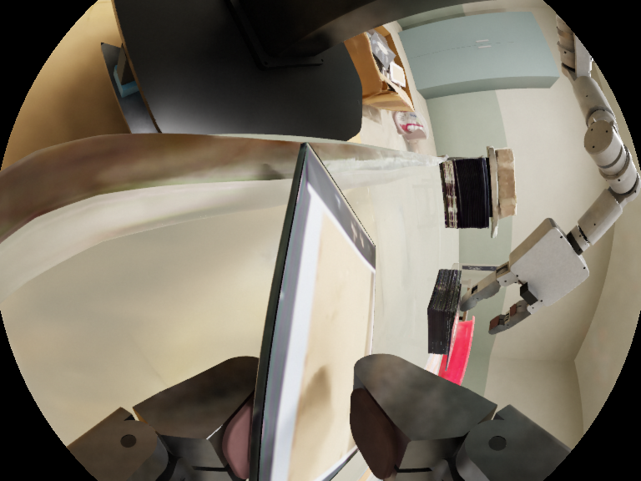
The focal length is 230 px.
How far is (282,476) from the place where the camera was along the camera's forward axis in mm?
49

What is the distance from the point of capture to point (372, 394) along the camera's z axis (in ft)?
0.187

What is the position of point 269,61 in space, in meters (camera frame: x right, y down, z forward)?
(-0.076, -0.265, 0.255)

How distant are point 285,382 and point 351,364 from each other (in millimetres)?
64

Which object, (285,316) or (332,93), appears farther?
(332,93)

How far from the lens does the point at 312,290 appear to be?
3.41 inches

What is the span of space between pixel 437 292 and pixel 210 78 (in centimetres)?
52.5

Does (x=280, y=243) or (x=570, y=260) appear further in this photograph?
(x=570, y=260)

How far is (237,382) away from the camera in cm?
6.3

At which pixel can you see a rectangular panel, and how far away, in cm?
[303,356], 7.5 cm

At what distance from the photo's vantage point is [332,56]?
39.3 centimetres

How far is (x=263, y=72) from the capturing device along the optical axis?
10.36 inches

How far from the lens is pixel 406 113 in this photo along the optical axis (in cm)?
132.0

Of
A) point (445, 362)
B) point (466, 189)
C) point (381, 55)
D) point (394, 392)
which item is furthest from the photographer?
point (381, 55)

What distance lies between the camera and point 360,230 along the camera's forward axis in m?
0.156

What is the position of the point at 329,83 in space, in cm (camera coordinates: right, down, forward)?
(1.8, -31.9, 38.4)

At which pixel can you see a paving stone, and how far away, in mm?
[504, 209], 483 mm

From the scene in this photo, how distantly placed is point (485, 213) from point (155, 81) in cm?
65.6

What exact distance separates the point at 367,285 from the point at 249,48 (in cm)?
35.1

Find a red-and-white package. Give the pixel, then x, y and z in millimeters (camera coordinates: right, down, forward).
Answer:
(403, 120), at (585, -843, 1363)
